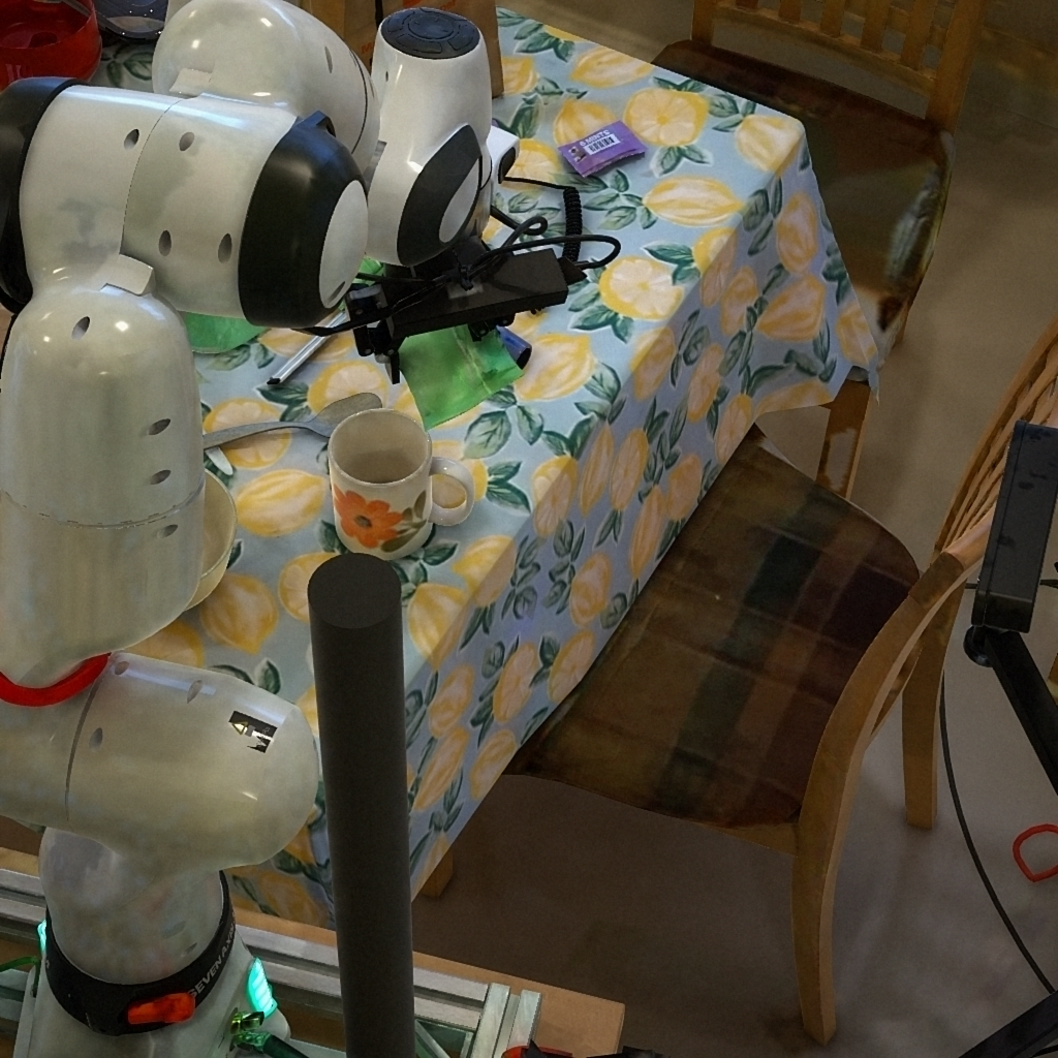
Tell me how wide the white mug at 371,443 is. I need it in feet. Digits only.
0.4
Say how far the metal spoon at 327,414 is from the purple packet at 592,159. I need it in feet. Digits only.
1.3
